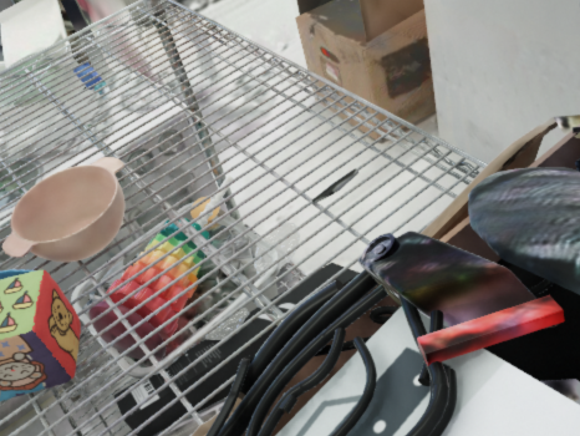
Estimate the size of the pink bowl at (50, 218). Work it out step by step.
Real span: about 12.3 cm
Edge pixels: (14, 209), (124, 209)
Span in pixels = 124 - 14 = 110 px
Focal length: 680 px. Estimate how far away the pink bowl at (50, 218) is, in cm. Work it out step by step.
Depth = focal length * real span / span in pixels = 680 * 12.3 / 110 = 76.0 cm
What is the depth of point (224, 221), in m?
1.435
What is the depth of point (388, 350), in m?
0.300
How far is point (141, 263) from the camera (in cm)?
125.0
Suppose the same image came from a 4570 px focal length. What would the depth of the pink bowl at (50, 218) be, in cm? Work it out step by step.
Depth = focal length * real span / span in pixels = 4570 * 12.3 / 110 = 511.0 cm
